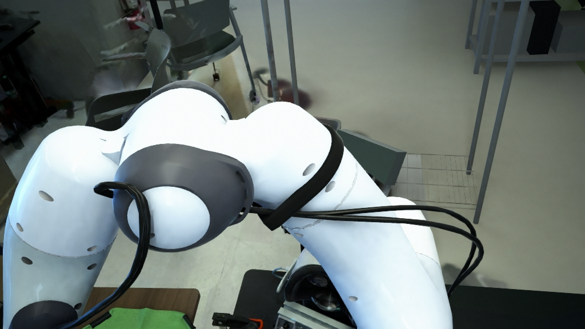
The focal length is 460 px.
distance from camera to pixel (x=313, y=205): 460 millimetres.
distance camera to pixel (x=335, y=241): 489 millimetres.
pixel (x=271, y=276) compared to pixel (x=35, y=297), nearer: Pixel (x=35, y=297).
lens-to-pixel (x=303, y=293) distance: 975 millimetres.
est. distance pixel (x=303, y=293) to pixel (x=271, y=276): 157 millimetres.
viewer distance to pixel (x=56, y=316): 471 millimetres.
